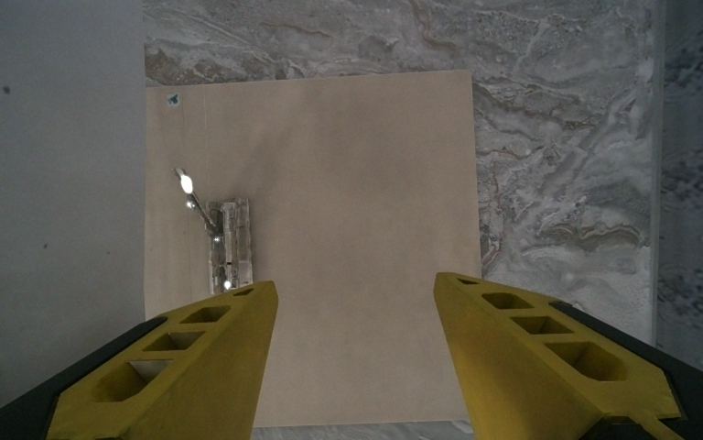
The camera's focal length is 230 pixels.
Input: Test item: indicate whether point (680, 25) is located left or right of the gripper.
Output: right
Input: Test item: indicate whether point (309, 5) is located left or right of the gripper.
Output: left
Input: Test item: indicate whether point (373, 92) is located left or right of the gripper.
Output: right
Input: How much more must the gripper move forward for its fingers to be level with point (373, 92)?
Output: 6.4 inches
